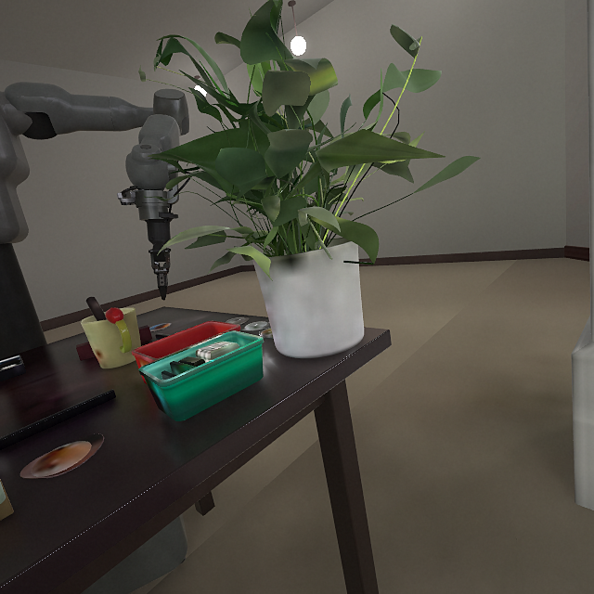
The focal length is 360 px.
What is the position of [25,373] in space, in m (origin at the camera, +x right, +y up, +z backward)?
(-0.552, -0.156, -0.722)

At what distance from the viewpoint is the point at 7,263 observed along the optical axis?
936 millimetres

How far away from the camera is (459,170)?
1.826 ft

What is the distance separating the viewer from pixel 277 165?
0.465 meters

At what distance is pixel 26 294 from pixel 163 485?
3.010 feet

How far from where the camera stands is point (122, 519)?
0.305m

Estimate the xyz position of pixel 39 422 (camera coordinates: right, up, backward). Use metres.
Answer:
(-0.334, -0.163, -0.460)

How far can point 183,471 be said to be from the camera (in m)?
0.343

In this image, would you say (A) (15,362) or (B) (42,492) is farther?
(A) (15,362)

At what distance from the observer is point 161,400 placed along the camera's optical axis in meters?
0.432

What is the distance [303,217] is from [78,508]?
38.2 centimetres

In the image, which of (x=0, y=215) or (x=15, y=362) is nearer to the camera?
(x=15, y=362)

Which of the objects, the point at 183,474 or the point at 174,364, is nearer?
the point at 183,474

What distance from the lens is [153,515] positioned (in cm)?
32.4

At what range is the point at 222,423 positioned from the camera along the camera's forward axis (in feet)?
1.327

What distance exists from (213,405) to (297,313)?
0.554 ft

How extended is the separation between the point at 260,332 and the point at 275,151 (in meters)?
0.370
